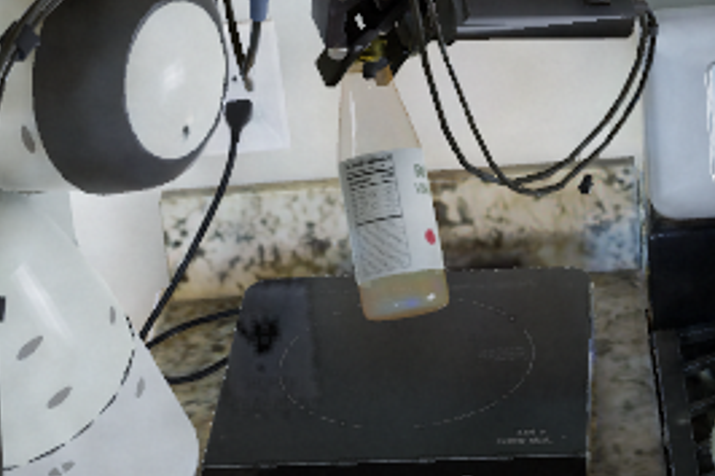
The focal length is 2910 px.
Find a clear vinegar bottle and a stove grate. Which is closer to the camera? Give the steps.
Clear vinegar bottle: at (391, 219), depth ≈ 179.6 cm
Stove grate: at (673, 380), depth ≈ 232.7 cm
Depths: 179.6 < 232.7
Closer to the camera: clear vinegar bottle
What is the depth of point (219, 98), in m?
1.273
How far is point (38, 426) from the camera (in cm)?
128.0
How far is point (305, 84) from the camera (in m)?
2.499
